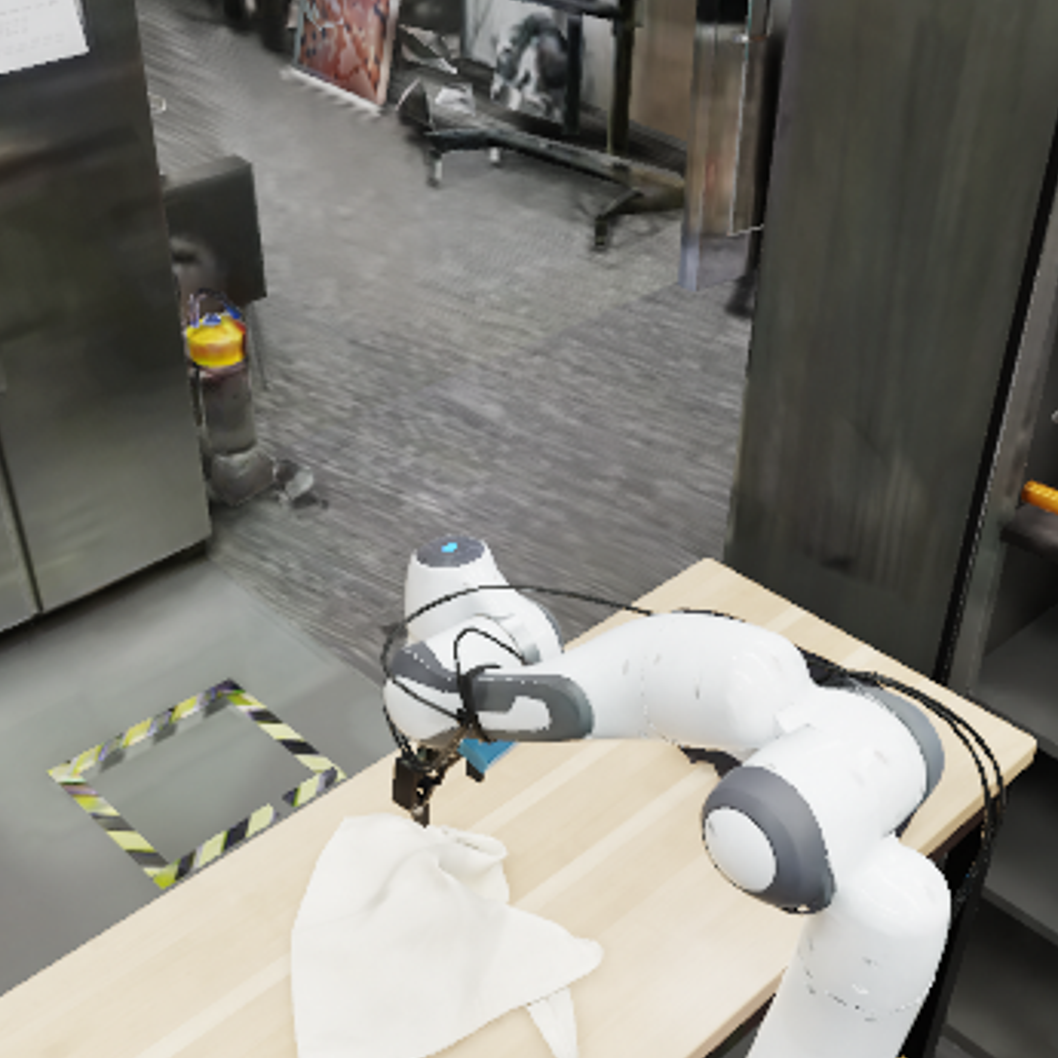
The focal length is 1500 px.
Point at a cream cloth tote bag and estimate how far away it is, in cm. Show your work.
Pixel: (391, 893)
Edges: (291, 970), (575, 1030)
Span in the image = sqrt((575 - 291)^2 + (1030 - 970)^2) = 290 px
Physical span: about 33.5 cm
Depth = focal length * physical span / span in the image = 1500 * 33.5 / 290 = 173.3 cm
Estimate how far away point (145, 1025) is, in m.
1.675
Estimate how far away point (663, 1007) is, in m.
1.705
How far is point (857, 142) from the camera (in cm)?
209.6
